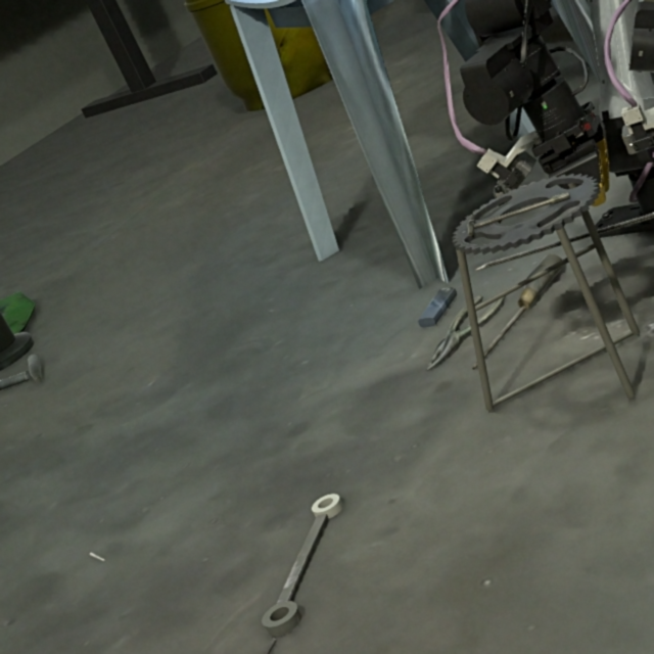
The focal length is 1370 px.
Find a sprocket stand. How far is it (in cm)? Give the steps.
Pixel: (523, 197)
Endpoints: (467, 310), (618, 280)
Size in the image = √((618 − 467)² + (310 − 280)²) = 154 px
Physical size ≈ 17.2 cm
Distance from the camera = focal length × physical size / size in the image = 1370 × 17.2 / 154 = 153.0 cm
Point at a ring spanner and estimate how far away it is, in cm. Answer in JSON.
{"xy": [279, 626], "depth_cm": 126.7}
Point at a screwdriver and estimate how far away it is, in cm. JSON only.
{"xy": [530, 292], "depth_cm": 168.8}
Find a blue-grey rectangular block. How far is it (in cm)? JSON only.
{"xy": [441, 297], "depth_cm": 180.2}
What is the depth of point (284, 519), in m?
1.471
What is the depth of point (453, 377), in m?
1.606
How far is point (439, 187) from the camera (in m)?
2.277
